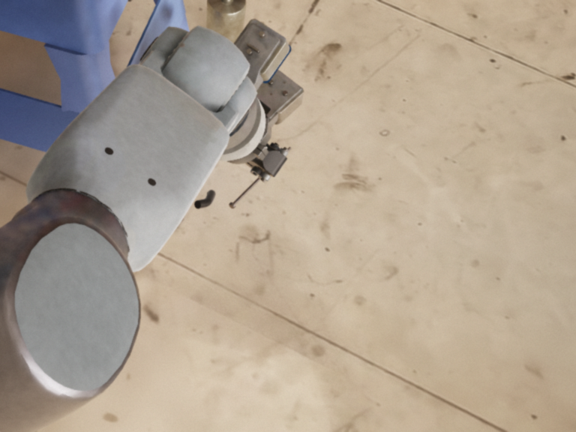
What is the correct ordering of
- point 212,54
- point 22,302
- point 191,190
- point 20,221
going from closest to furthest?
point 22,302 → point 20,221 → point 191,190 → point 212,54

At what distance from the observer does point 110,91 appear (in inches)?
23.90

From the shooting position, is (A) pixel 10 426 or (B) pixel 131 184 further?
(B) pixel 131 184

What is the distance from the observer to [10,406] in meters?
0.400

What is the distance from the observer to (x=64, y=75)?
37.68 inches

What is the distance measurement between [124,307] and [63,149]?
140 mm

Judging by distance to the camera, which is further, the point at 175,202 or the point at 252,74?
the point at 252,74

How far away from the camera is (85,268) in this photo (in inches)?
17.33

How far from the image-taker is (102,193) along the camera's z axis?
0.530 meters

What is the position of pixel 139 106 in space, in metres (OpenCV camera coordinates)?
(-0.103, -0.076, 0.609)

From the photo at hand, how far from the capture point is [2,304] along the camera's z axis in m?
0.392

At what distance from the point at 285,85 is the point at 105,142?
374mm

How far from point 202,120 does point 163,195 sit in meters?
0.102

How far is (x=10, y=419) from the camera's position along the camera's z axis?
40.7 cm

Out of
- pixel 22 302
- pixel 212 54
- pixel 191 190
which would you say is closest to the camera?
pixel 22 302

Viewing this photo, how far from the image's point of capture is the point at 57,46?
3.055 ft

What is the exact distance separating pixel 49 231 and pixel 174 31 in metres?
0.335

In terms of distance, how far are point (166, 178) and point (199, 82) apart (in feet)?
0.501

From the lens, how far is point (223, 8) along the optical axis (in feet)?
4.207

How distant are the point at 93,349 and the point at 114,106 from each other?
0.219m

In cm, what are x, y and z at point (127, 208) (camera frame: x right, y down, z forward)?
(-9.9, -0.4, 53.8)

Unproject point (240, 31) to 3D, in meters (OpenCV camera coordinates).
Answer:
(-0.072, -0.278, 1.327)

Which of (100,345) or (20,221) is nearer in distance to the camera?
(100,345)
